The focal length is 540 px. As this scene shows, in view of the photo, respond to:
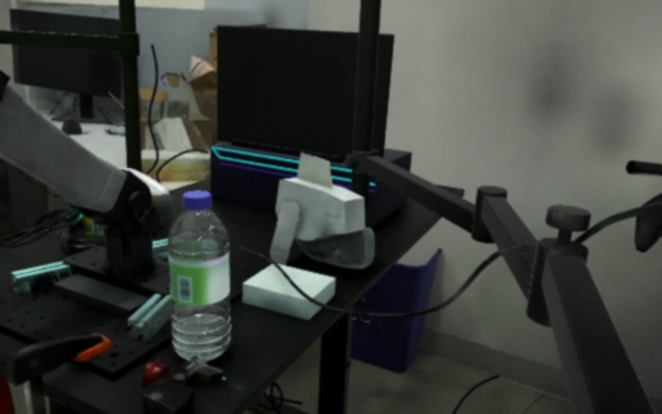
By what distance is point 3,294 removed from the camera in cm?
72.9

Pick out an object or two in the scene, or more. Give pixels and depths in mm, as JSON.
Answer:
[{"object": "water bottle", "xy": [193, 324], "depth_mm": 591}, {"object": "boxy white-grey gadget", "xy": [339, 234], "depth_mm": 848}]

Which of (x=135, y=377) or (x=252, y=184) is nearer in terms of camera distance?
(x=135, y=377)

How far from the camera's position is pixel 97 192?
2.115 feet

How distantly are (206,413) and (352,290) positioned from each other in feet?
1.067

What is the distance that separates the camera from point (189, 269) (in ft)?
1.877

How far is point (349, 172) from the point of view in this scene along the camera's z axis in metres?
1.037

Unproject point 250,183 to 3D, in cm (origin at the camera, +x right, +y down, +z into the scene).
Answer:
(-17.1, -5.1, 114.7)

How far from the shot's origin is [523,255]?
40.7cm

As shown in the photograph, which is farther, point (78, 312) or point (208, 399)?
point (78, 312)

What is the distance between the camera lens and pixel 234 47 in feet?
3.674

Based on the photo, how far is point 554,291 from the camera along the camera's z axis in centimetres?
30.5

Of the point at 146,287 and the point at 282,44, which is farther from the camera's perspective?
the point at 282,44

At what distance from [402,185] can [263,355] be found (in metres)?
0.284

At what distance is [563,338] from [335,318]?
0.498 meters

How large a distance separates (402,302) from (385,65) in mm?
1104

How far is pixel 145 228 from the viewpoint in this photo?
71.6 centimetres

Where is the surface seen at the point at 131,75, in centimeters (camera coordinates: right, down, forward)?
(-39.9, -26.2, 108.1)
